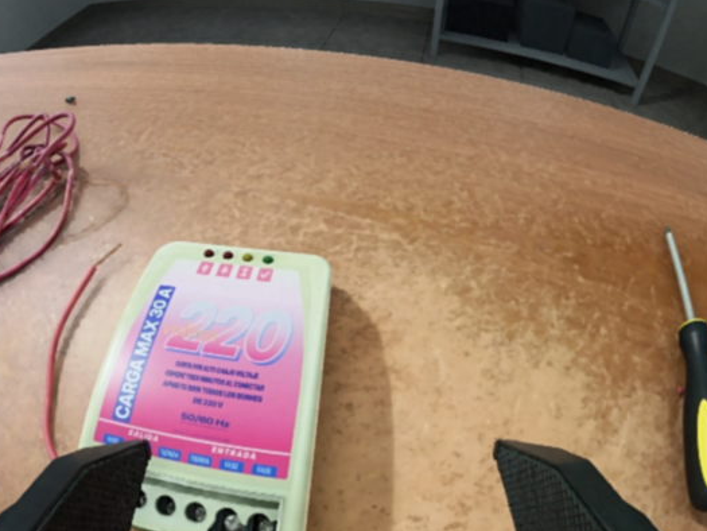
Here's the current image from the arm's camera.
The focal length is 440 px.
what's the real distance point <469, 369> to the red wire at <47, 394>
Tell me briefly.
Straight line: 7.1 inches.
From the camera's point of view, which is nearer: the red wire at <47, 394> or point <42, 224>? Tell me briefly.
That would be the red wire at <47, 394>.
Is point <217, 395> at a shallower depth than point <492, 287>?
Yes.
